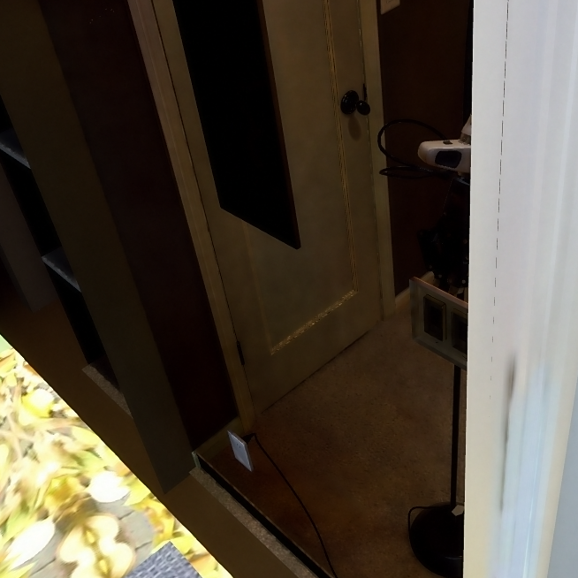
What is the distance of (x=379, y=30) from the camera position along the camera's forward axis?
2.125 meters

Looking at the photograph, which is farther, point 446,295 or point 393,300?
point 393,300

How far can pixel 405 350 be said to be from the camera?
8.705 ft

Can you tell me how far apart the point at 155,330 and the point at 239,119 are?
39.69 inches

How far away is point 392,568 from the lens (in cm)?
204.0

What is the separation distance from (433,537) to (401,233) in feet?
3.416

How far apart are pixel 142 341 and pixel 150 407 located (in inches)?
9.27

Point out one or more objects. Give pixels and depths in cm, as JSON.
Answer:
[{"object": "floor lamp", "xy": [444, 523], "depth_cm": 206.9}, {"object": "wall socket", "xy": [240, 456], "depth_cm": 198.5}]

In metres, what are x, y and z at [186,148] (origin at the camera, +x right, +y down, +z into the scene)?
(-0.251, -0.344, 1.823)

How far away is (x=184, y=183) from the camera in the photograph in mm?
1859

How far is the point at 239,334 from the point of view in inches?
89.31

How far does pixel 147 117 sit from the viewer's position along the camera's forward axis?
1721 millimetres

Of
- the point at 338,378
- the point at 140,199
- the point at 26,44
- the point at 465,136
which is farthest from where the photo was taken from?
the point at 338,378

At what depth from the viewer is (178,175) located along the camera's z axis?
1834mm

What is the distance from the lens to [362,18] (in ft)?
6.721

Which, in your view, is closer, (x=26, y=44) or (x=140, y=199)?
(x=26, y=44)

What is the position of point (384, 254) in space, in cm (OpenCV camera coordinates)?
(32.7, -11.7, 259.1)

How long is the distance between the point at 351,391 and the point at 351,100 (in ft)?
3.183
